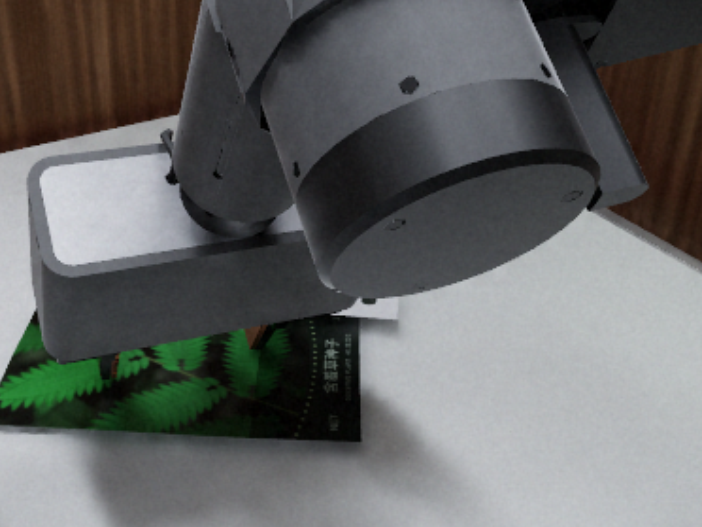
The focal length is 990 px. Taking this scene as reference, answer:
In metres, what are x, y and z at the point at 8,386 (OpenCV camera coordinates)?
(-0.164, 0.059, 0.471)

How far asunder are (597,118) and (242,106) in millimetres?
102

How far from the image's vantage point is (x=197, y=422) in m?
0.459

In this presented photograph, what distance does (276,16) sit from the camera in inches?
7.53

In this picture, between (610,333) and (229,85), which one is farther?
(610,333)

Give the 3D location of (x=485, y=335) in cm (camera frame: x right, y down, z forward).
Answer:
(7.3, 3.9, 53.9)

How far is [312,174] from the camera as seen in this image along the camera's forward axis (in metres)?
0.188

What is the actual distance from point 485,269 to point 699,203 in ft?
1.679

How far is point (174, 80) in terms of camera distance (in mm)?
752

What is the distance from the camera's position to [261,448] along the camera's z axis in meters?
0.453

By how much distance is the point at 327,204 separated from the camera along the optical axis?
18.4cm

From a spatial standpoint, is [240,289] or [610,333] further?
[610,333]

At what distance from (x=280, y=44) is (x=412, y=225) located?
0.045 meters

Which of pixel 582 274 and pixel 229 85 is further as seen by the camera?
pixel 582 274

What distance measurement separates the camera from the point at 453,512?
0.428 metres

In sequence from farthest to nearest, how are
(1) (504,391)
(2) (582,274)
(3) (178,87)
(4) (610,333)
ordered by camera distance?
(3) (178,87) > (2) (582,274) > (4) (610,333) > (1) (504,391)

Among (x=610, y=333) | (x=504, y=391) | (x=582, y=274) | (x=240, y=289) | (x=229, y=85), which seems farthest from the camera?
(x=582, y=274)

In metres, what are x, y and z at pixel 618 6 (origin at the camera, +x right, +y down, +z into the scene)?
(0.059, -0.056, 0.218)

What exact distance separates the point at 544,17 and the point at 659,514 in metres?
0.279

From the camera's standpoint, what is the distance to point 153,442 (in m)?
0.451

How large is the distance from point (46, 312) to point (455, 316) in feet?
0.845

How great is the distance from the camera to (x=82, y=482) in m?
0.427

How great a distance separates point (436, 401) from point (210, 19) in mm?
280
